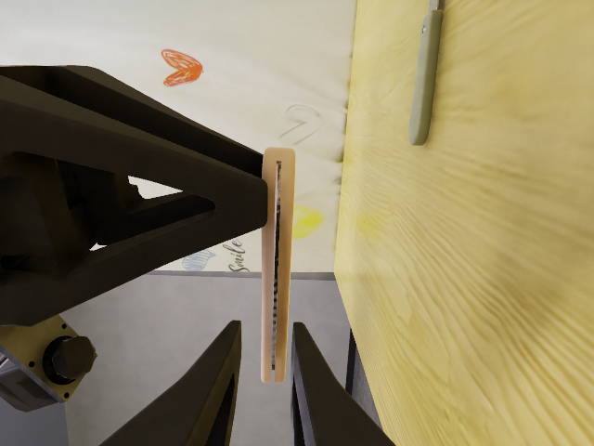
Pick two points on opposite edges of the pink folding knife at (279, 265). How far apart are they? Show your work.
Physical size ~ 1.0 cm
Endpoints: (261, 265), (291, 265)
Size in pixels = 291 - 261 = 30 px
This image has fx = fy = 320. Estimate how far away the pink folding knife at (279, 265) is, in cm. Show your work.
Depth = focal length * physical size / size in pixels = 320 * 1.0 / 30 = 10.7 cm
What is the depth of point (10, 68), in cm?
9.3
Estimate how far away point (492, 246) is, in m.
0.18
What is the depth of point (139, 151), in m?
0.08
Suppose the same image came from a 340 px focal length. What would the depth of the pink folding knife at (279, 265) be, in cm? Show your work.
Depth = focal length * physical size / size in pixels = 340 * 1.0 / 30 = 11.3 cm
